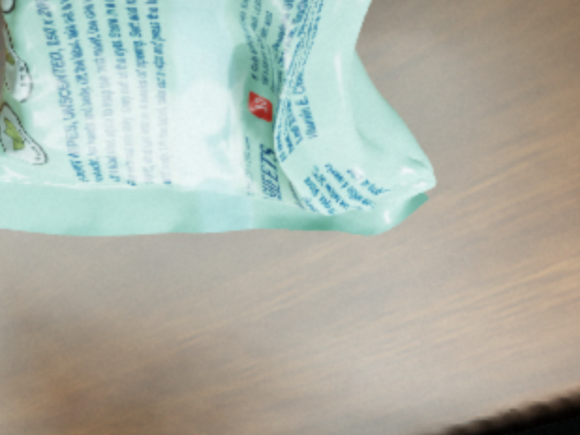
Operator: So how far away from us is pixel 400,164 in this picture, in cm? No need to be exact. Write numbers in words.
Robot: Eighteen centimetres.
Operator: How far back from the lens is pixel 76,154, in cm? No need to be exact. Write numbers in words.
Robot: Seventeen centimetres.
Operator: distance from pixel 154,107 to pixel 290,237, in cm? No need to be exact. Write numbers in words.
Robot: Eight centimetres.
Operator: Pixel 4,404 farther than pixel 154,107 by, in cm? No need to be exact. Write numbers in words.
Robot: Sixteen centimetres.
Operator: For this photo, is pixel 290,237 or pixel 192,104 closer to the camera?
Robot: Pixel 192,104.
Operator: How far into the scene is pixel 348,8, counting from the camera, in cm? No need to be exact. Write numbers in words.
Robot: Fourteen centimetres.
